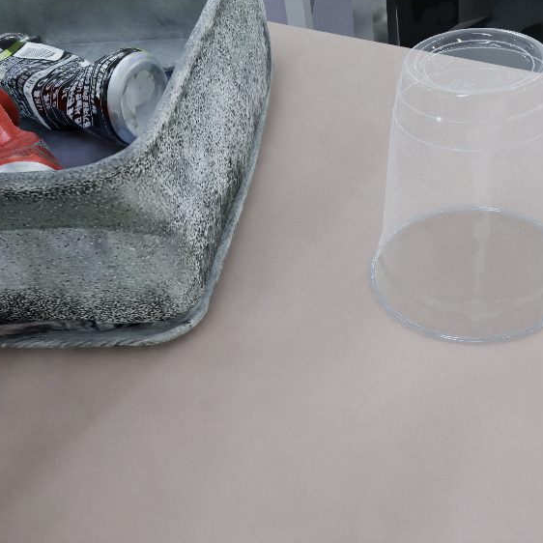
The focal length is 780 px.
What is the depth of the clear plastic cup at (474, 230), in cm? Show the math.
Physical size ≈ 12.7 cm
Opposite edges: (474, 28), (474, 342)
Size in pixels = 342 − 28 = 314 px
Depth = focal length × physical size ÷ size in pixels = 780 × 12.7 ÷ 314 = 31.5 cm
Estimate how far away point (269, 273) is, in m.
0.372
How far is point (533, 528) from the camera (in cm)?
26.0
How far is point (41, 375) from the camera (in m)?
0.336
